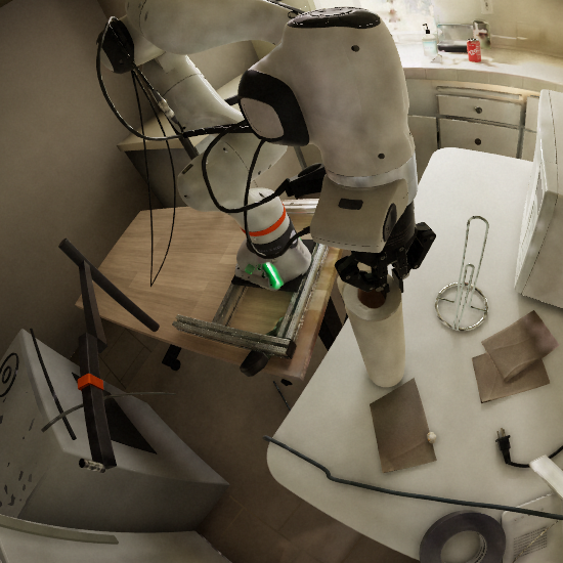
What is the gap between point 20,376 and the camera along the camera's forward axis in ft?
2.65

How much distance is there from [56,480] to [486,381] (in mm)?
1080

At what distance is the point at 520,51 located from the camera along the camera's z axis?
0.94 m

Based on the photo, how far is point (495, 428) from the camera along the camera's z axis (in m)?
0.45

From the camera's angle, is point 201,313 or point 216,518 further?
point 216,518

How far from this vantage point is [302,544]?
97.6cm

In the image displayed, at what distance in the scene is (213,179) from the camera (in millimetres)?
535

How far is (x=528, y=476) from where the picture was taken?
36.3cm

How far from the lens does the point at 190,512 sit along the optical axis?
3.473 feet

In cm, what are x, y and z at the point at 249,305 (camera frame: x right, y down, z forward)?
(-9.0, 6.8, 86.1)

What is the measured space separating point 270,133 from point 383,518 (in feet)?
2.10

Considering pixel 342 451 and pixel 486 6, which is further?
pixel 486 6

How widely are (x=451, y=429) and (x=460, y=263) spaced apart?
411 mm

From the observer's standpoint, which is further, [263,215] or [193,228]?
[193,228]

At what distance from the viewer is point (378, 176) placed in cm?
22.9

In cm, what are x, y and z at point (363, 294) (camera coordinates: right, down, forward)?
(12.3, 2.0, 44.8)

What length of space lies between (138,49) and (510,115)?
145.2cm
